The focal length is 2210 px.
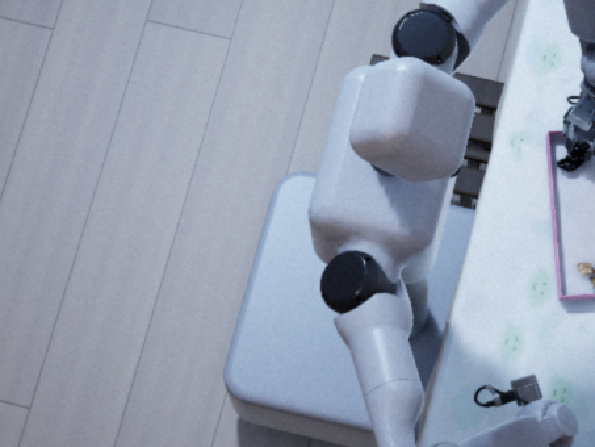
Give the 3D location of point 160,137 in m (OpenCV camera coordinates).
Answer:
(-0.287, -0.181, 4.652)

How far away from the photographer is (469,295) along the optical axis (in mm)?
3976

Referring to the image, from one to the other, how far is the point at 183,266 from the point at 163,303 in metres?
0.09

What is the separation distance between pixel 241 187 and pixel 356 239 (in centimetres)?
129.1

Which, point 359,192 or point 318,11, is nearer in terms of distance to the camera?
point 359,192

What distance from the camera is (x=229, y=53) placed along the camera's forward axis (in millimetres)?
4701

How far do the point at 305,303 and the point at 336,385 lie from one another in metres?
0.17

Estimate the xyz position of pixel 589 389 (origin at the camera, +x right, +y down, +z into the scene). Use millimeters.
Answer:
(516, 294, 3912)

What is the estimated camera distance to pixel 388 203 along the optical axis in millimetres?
3332

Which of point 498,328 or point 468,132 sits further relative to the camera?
point 498,328

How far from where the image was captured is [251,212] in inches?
180.79

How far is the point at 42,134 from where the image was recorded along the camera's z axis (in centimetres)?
466.8

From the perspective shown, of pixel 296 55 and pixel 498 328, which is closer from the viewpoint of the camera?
pixel 498 328

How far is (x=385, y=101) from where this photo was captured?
119.41 inches

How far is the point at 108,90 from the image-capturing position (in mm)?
4691

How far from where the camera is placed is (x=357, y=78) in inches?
133.83

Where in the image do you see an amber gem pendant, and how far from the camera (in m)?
[587, 270], 3.963 m

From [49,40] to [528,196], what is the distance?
1.23 meters
